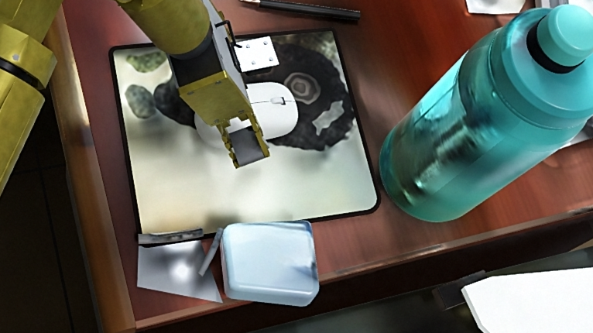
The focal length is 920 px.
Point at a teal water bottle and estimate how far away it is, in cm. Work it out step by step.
Location: (499, 139)
Edge pixels: (449, 71), (539, 161)
Size in the image = √((539 - 449)² + (161 - 71)²) = 127 px
Physical size ≈ 10.5 cm
Depth = focal length × physical size / size in the image = 920 × 10.5 / 127 = 76.1 cm
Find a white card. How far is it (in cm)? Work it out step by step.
Location: (155, 264)
Edge pixels: (179, 295), (181, 243)
Size in the image = √((181 - 179)² + (295 - 243)²) = 52 px
Physical size ≈ 4.8 cm
Depth = focal length × physical size / size in the image = 920 × 4.8 / 52 = 84.9 cm
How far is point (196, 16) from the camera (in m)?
0.657
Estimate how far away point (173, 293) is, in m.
0.840
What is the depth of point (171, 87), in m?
0.922
